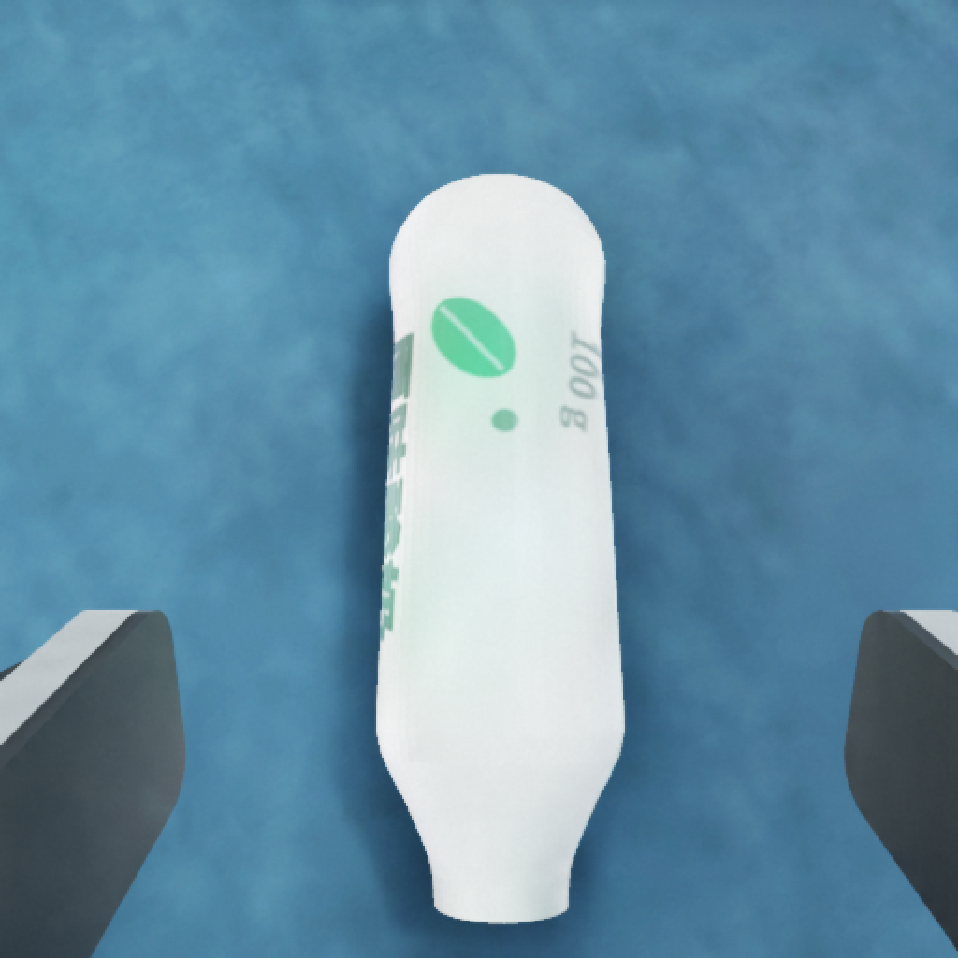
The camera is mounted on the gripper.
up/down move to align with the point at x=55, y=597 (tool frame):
Down 2.0 cm.
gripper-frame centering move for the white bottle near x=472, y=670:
Left 0.5 cm / down 1.3 cm.
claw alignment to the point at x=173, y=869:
Left 5.9 cm / down 6.2 cm.
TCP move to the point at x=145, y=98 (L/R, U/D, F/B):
Left 8.1 cm / up 7.9 cm / forward 12.5 cm.
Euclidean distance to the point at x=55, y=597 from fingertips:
11.2 cm.
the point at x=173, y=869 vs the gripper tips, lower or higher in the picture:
Lower.
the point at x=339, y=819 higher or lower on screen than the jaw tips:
Lower.
